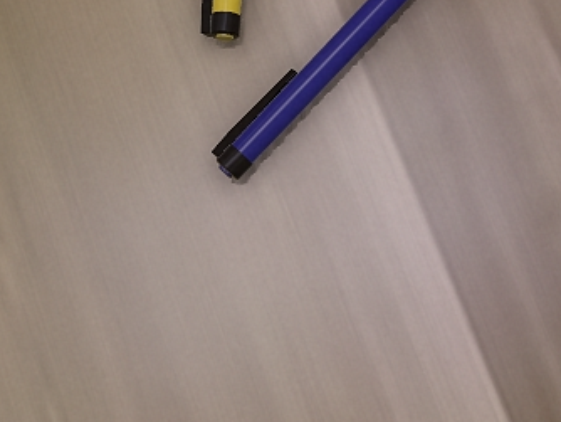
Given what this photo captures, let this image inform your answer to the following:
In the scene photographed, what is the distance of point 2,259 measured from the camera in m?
0.378

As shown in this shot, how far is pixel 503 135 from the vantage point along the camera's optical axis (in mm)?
369

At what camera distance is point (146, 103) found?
1.251 ft

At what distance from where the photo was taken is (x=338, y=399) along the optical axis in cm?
36.2

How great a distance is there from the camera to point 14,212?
0.380 metres

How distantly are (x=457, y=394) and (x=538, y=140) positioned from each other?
8.5cm

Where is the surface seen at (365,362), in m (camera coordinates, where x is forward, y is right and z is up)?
(0.363, 0.027, -0.047)

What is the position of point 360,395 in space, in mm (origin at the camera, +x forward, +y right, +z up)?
(361, 25, -57)

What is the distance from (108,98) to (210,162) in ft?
0.134

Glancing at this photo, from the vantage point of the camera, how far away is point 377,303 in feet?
1.197

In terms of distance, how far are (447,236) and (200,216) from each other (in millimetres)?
80

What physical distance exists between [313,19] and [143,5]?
58 millimetres

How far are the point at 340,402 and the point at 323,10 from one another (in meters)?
0.127

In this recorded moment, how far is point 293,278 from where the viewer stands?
1.209ft

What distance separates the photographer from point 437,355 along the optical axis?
14.21 inches

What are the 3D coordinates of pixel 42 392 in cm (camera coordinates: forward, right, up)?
(37.0, -7.4, -5.6)

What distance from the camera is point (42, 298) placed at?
0.375m
